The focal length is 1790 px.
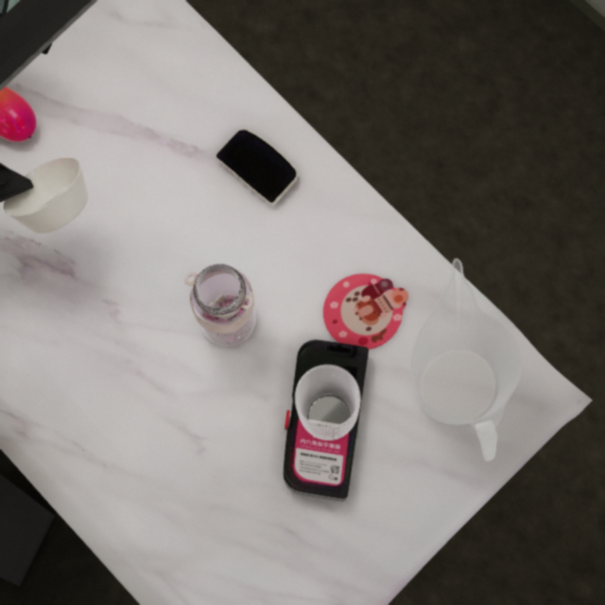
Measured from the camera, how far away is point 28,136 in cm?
263.1

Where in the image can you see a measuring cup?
(319, 388)

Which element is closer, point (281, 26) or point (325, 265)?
point (325, 265)

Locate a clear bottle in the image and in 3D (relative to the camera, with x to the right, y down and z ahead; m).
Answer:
(232, 319), at (-0.095, 0.022, 2.423)

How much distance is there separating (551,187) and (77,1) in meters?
2.665

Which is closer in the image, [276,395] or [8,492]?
[276,395]

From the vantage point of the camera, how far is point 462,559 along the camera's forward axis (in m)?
3.208

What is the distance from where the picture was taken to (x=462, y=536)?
321.7 cm

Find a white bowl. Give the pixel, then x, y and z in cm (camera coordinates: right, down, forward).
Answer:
[60,198], at (-32.4, -13.8, 239.4)

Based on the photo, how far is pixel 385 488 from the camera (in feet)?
8.294

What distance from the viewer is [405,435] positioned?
2.545 metres

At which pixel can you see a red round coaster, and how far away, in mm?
[367,319], 2583 mm

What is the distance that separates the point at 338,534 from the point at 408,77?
1.195 m

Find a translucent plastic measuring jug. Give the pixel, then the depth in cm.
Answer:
[445,379], 256.2 cm

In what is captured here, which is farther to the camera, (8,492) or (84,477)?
(8,492)

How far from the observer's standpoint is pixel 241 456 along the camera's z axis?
254.4 centimetres

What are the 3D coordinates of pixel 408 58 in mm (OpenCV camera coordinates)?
(204, -469, 3437)

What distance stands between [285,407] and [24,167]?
532 mm

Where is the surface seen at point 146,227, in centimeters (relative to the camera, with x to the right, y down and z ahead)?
(-22.8, -11.0, 262.8)

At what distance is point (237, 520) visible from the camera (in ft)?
8.276

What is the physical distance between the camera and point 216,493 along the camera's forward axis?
8.308 feet

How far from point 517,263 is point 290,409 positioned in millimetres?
911
